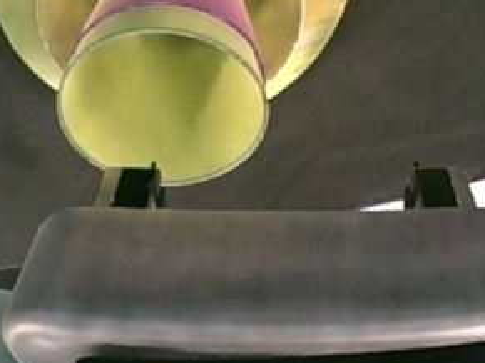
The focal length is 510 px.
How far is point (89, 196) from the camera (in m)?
0.390
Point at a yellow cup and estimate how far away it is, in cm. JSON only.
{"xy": [194, 72], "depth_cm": 23.9}
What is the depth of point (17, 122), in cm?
32.6
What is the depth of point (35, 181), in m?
0.371
